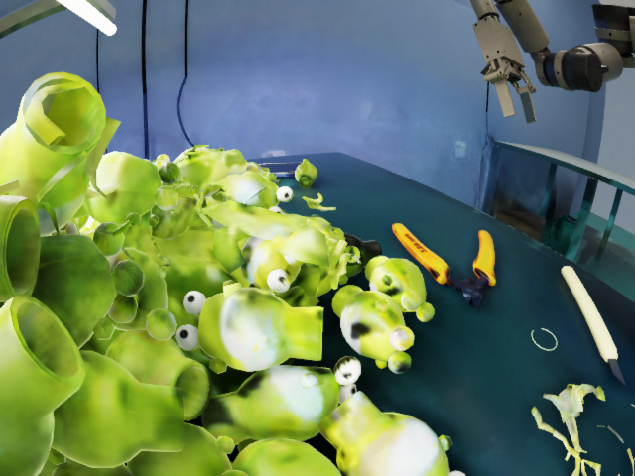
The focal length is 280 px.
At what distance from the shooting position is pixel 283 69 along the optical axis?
3.215ft

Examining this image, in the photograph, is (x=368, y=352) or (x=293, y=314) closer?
(x=293, y=314)

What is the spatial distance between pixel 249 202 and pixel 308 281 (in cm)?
5.4

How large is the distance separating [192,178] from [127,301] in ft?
0.313

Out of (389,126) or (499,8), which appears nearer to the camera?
(499,8)

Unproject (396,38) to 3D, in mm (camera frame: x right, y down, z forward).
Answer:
(364, -924, 1051)

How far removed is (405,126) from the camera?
1.266 m

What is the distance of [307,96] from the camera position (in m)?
1.060

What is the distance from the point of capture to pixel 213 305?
0.317 feet

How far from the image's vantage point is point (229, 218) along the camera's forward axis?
13.4cm

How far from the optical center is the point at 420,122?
4.210 feet

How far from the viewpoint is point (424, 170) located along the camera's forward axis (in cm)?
141.3

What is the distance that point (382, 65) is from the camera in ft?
3.596

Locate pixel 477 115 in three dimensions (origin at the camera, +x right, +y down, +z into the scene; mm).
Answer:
(947, -724, 1386)

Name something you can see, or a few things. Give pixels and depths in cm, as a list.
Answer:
- yellow handled wire cutters (426,255): 21.1 cm

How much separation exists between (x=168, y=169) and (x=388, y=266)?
123 millimetres

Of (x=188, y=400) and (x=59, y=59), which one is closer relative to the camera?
(x=188, y=400)

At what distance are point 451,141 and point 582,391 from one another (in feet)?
5.182
